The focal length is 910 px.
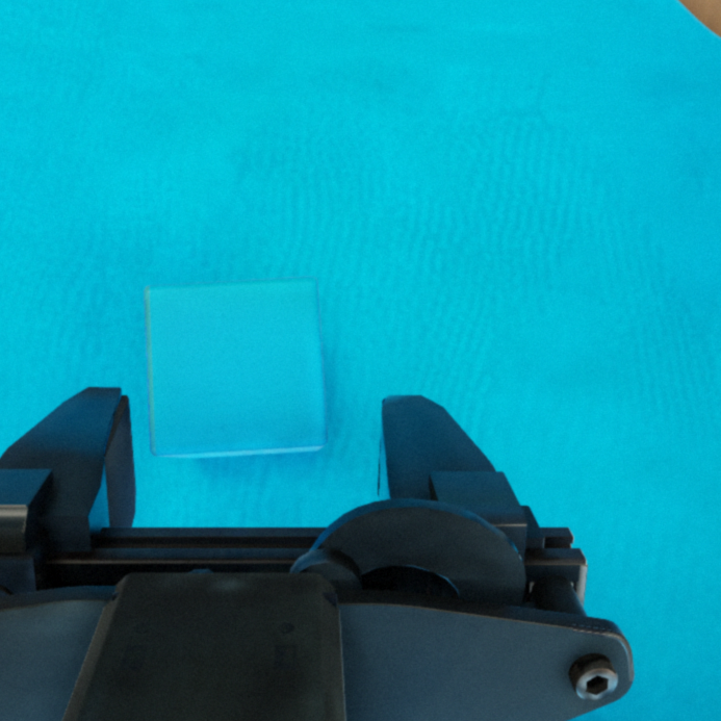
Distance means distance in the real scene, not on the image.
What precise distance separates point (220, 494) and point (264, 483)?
11mm

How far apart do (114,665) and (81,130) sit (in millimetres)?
156

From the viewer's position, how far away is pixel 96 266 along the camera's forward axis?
213 millimetres

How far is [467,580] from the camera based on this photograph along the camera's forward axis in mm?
120

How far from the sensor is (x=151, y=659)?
0.314 feet

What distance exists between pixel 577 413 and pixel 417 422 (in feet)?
0.234

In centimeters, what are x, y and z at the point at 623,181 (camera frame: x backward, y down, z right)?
(-22.2, -4.3, 6.3)

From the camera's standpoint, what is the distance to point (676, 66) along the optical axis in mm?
229

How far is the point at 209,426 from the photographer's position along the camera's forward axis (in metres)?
0.151

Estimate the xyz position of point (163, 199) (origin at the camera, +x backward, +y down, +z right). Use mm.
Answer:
(-212, -38, -47)

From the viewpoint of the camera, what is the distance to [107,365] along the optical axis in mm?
210

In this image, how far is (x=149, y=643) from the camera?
98 millimetres

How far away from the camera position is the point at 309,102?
0.718 feet

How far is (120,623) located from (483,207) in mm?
148
